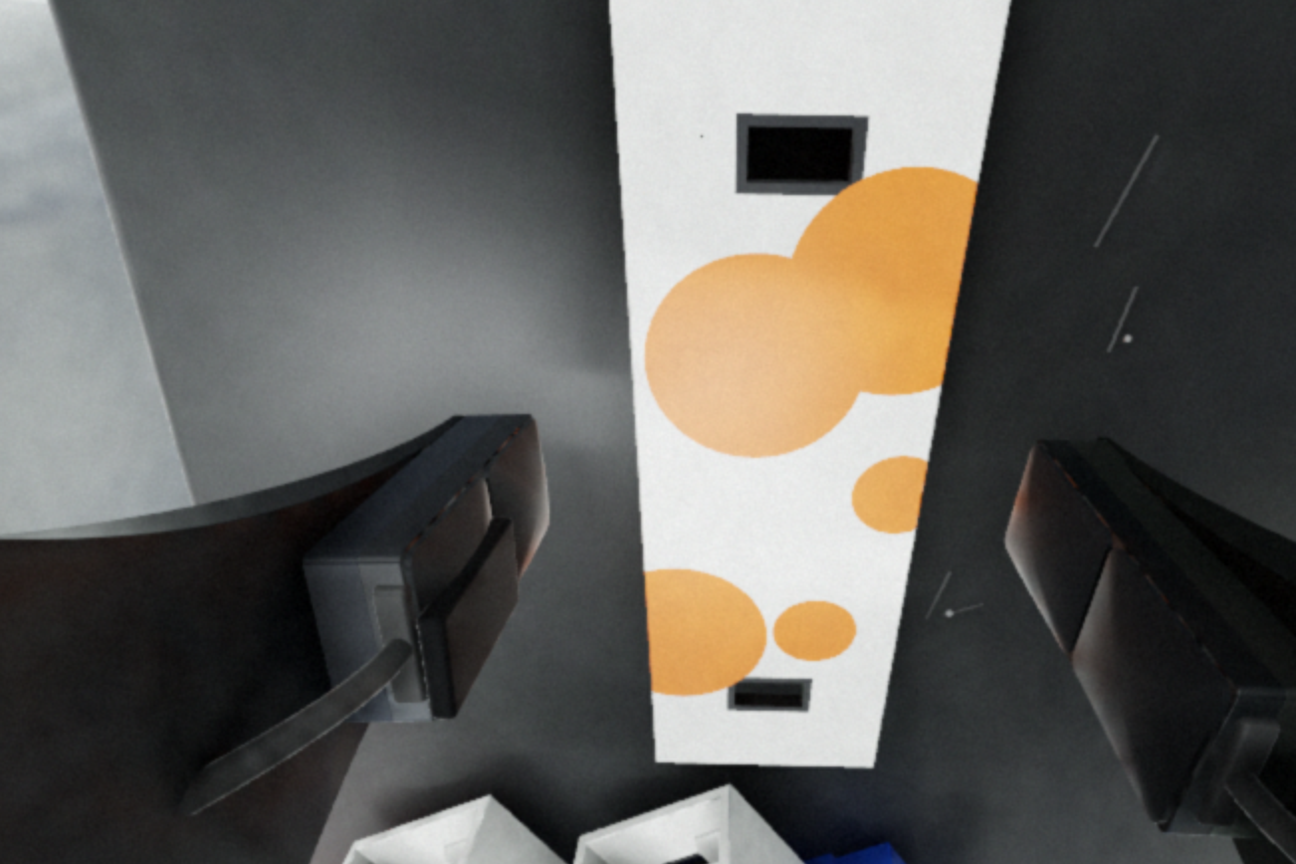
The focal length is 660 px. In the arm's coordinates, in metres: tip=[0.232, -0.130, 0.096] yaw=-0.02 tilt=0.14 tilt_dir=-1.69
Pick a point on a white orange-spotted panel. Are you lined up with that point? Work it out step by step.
White orange-spotted panel: at (763, 446)
Going straight down, the gripper lands at: (773, 453)
Gap right in the image ≈ -0.002 m
Gap up in the image ≈ 0.001 m
Image right, in the arm's axes = (cos(yaw), sin(yaw)) = (cos(-0.02), sin(-0.02)) = (1.000, -0.020)
Image up, in the arm's axes = (-sin(yaw), cos(yaw)) = (0.020, 1.000)
Move = gap right × image right + gap up × image up = -0.002 × (1.000, -0.020) + 0.001 × (0.020, 1.000) = (-0.002, 0.001) m
Goal = tip + move = (0.232, -0.130) + (-0.002, 0.001) = (0.230, -0.129) m
Length of the move = √((-0.002)² + 0.001²) = 0.002 m
Lined up (within 0.02 m)? 0.002 < 0.02, so yes
